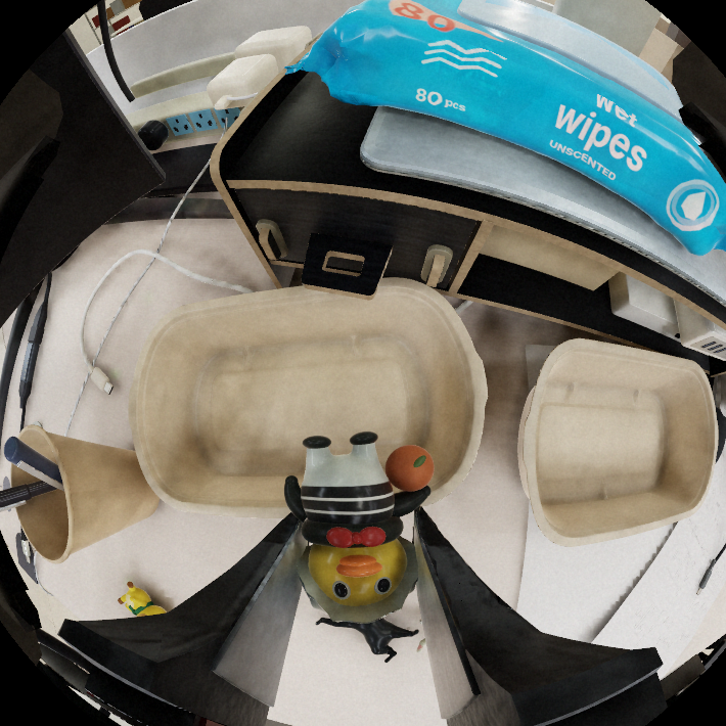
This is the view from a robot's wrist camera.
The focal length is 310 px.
Ranking the beige container @ column 647, row 469 and the dark blue pen @ column 44, row 466 by distance from the camera, which comes out farther?
Answer: beige container
Estimate depth: the blue wet wipes pack @ column 469, row 74. In cm, please. Roughly is fine. Just the number.
Answer: 7
How far into the scene is the point at column 181, row 442, counting from the camera in cm? Roughly is fine. Just the number.
Answer: 17
how much deeper in the frame is the point at column 640, row 434 than the point at column 217, row 154
In cm, please. Roughly is fine. Just the number.
Answer: 8
Find the difference in distance from the camera, the point at column 28, row 359 versus the point at column 656, row 169. In cm, please. Roughly is fine. Just the number.
Answer: 14
is the point at column 136, row 467 further away than 29 centimeters from cam
True or false?
Answer: False
Checking: how far is the point at column 537, row 278 from my camera right now in cm? Roughly is fine. Just the number.
Answer: 16
Now find how far the dark blue pen @ column 44, row 466 is from the blue wet wipes pack @ column 469, row 74. In cm, please. Roughly is fine. Just the number.
Answer: 22
